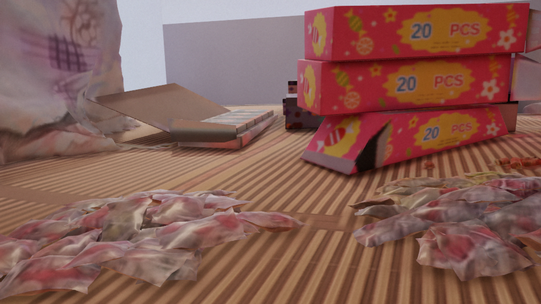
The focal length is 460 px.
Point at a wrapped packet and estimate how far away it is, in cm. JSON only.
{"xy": [481, 197], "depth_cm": 24.7}
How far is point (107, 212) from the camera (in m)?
0.265
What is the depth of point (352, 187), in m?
0.368
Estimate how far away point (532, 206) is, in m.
0.240
